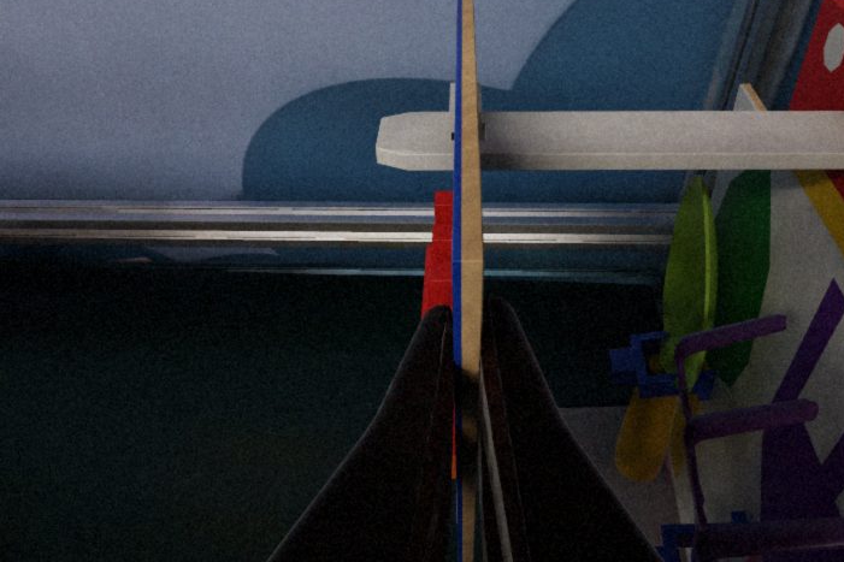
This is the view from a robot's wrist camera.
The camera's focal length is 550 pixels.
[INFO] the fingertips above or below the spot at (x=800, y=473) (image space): Above.
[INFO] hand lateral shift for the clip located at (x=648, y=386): Right 87 millimeters.
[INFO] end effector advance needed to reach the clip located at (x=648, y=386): 83 millimeters.
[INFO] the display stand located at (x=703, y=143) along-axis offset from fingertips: 43 millimeters.
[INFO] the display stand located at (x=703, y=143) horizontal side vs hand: Right.
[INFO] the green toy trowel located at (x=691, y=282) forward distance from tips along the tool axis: 112 millimeters.
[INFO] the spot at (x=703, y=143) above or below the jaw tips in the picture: Above.
